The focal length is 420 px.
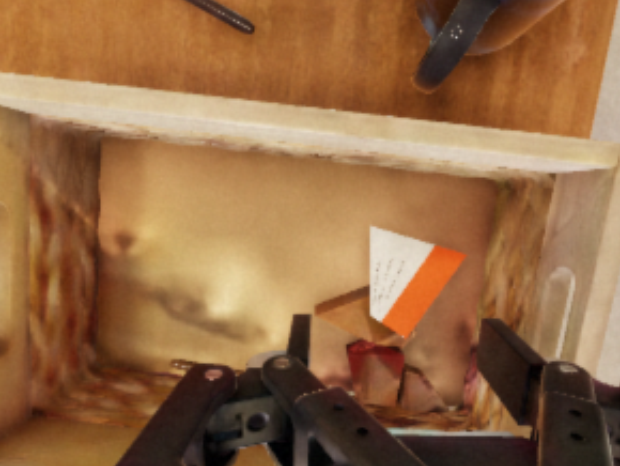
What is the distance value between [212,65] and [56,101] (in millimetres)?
133

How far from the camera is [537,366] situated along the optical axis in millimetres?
120

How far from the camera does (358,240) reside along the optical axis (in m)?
0.291

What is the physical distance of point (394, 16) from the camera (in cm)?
28.5

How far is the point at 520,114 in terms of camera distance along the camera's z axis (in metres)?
0.287

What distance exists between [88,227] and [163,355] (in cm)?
10.5

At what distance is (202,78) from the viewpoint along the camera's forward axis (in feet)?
0.960

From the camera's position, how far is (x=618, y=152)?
0.173 meters

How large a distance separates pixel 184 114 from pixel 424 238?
181 millimetres

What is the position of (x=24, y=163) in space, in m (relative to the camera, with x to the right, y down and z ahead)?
(-0.149, -0.034, 0.223)

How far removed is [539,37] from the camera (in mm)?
282

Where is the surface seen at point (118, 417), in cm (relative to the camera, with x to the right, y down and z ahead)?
(-11.5, 11.3, 24.3)

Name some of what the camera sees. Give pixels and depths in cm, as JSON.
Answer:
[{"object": "card", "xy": [392, 268], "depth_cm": 27.3}]

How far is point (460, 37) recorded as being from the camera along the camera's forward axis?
8.08 inches
